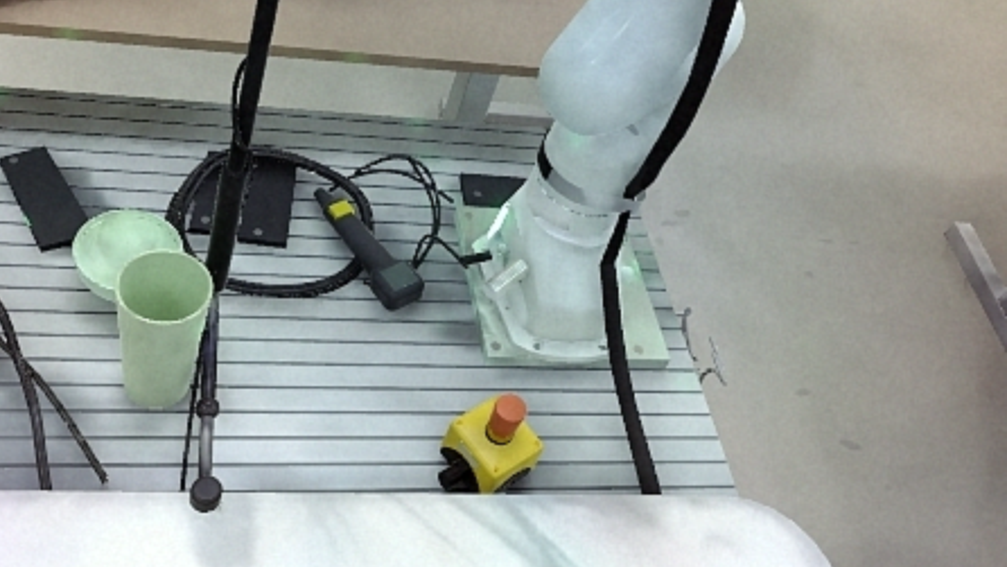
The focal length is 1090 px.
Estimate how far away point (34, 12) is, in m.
1.220
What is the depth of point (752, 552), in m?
1.066
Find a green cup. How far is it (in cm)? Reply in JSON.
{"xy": [150, 310], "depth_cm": 108.1}
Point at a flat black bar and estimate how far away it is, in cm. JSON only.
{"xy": [55, 213], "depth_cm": 122.0}
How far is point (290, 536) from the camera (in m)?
0.972
